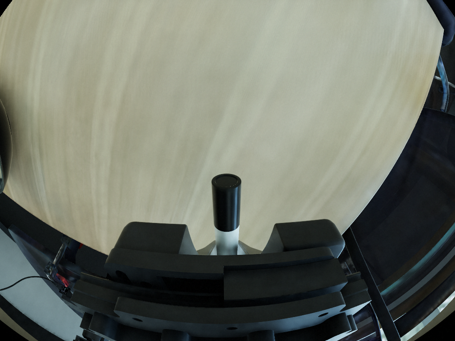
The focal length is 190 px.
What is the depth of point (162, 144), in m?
0.183
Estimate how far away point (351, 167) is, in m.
0.200
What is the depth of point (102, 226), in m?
0.244
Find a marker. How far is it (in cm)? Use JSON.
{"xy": [224, 248], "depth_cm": 13.1}
